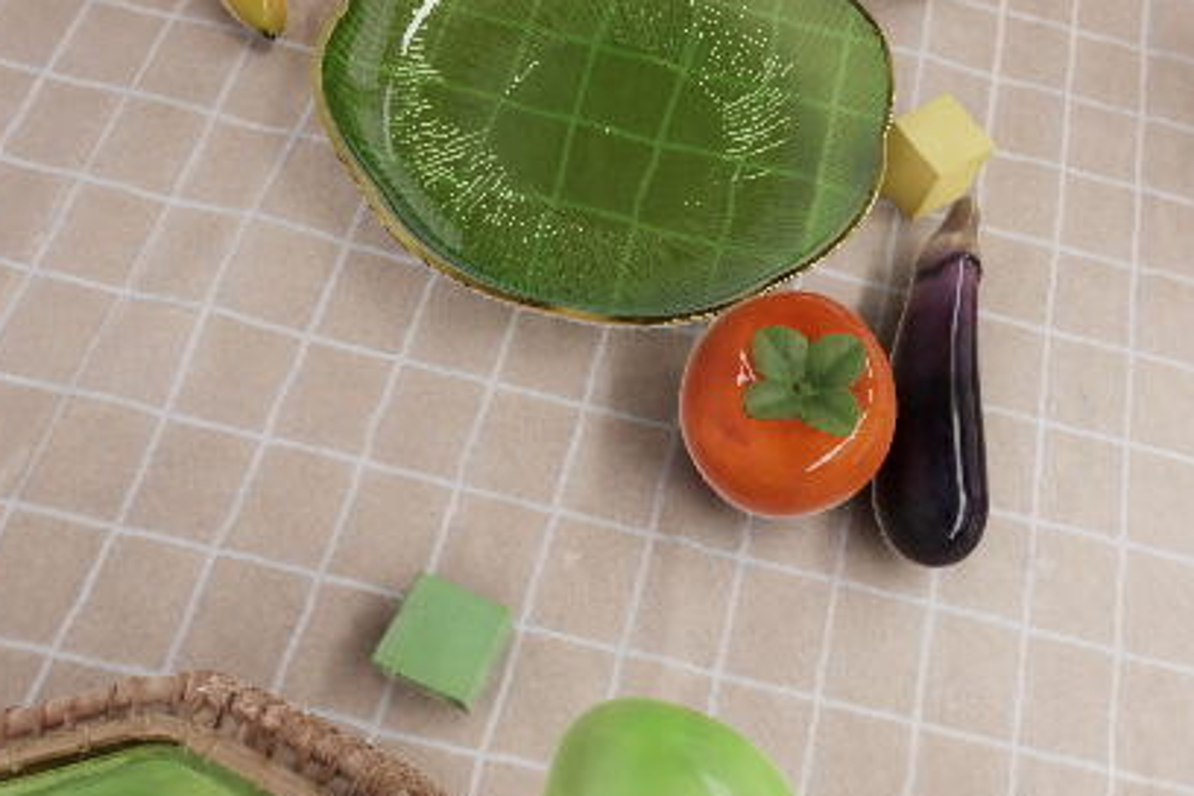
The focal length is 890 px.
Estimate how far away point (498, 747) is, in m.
0.322
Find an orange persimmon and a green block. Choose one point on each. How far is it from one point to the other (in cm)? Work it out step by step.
Orange persimmon: pixel (806, 361), depth ~ 32.6 cm
Green block: pixel (428, 630), depth ~ 30.0 cm
Difference in the image plane ~ 16.2 cm
Depth difference = 32.6 - 30.0 = 2.6 cm
Distance = sqrt(difference in the image plane**2 + depth difference**2) = sqrt(16.2**2 + 2.6**2) = 16.4 cm
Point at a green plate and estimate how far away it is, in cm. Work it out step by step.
Pixel: (624, 179)
Edges: (325, 26), (886, 166)
Apparent size = sqrt((886 - 325)**2 + (166 - 26)**2) = 578 px
True size ~ 24.7 cm
Depth = focal length * true size / apparent size = 890 * 24.7 / 578 = 38.0 cm
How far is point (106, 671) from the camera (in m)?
0.315
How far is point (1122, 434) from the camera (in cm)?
39.5
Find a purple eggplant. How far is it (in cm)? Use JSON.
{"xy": [943, 381], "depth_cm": 34.8}
